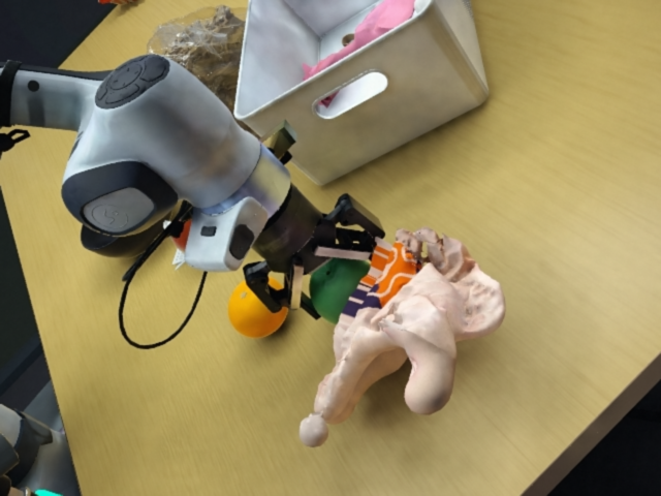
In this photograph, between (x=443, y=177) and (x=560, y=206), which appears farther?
(x=443, y=177)

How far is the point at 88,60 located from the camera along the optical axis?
1.972m

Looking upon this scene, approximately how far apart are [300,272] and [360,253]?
2.61 inches

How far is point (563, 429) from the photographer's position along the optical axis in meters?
0.663

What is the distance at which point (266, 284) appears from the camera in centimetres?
81.7

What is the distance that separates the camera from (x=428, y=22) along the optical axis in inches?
33.98

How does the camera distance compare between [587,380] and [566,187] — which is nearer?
[587,380]

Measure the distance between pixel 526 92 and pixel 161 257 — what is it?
2.000 ft

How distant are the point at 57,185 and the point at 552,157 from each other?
1136mm

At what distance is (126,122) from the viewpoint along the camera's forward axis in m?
0.649

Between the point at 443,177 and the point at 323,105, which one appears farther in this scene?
the point at 323,105

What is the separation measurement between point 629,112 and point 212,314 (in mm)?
579

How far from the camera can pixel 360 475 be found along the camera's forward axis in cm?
76.1

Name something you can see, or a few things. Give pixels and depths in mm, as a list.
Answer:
- pale pink crumpled cloth (430,328): 636 mm

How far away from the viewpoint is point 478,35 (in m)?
1.045

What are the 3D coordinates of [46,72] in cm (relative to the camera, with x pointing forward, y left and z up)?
(76.6, 27.9, 17.2)

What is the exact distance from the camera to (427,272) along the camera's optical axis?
2.344 ft

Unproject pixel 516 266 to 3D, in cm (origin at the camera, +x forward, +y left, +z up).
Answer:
(79.0, -18.9, -1.8)
